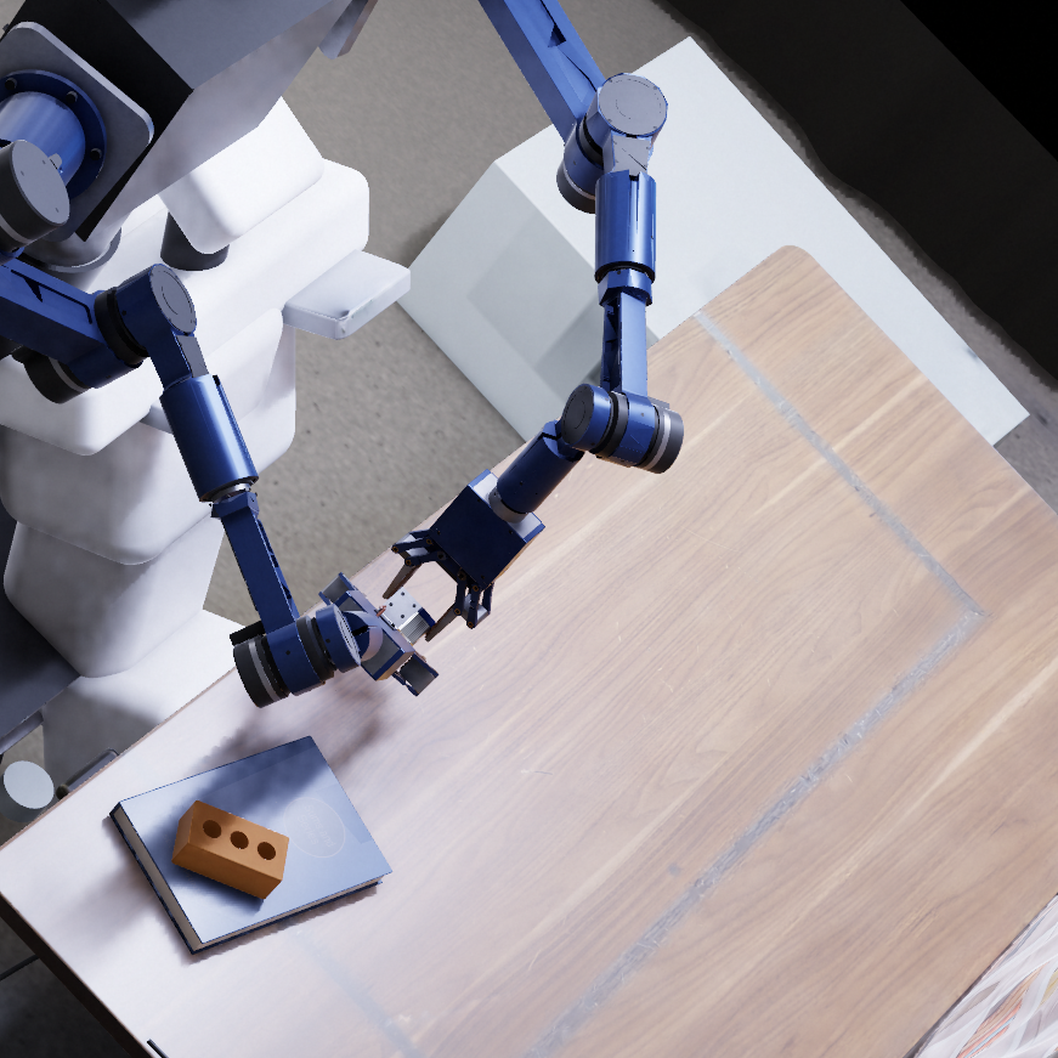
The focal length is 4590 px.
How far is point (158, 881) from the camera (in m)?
4.335
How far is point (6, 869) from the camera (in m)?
4.272
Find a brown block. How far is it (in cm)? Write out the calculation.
Pixel: (224, 841)
Endpoints: (177, 828), (284, 871)
Span in the image = sqrt((284 - 177)^2 + (871 - 828)^2) = 115 px
Physical span ≈ 10.9 cm
Distance from the camera = focal length * physical span / span in the image = 4590 * 10.9 / 115 = 435.1 cm
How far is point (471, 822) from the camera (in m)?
4.576
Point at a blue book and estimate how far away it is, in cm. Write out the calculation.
Pixel: (326, 875)
Endpoints: (221, 765), (280, 921)
Span in the image = sqrt((280 - 221)^2 + (921 - 765)^2) = 167 px
Physical span ≈ 16.5 cm
Distance from the camera = focal length * physical span / span in the image = 4590 * 16.5 / 167 = 453.5 cm
